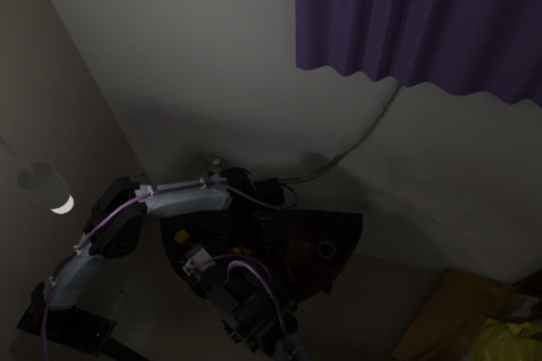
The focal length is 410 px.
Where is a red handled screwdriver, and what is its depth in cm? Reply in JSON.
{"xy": [291, 283], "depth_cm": 99.3}
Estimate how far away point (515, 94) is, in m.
0.796
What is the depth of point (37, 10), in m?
0.923
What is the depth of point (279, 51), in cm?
91.0
